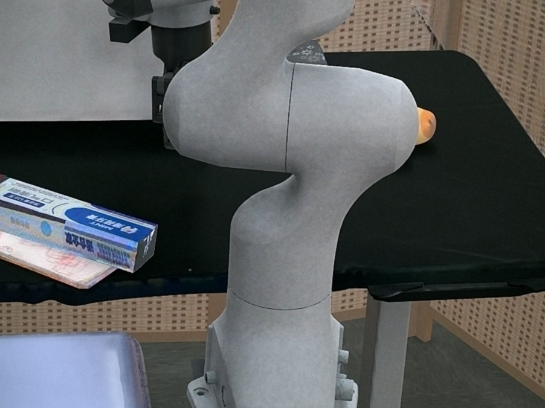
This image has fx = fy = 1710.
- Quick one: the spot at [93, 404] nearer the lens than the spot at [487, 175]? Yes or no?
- yes
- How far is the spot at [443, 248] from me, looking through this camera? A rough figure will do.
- Roughly 7 ft from the viewpoint.
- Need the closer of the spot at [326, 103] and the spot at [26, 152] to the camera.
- The spot at [326, 103] is in front.
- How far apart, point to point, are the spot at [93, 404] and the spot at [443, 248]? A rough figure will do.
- I'd say 2 ft.
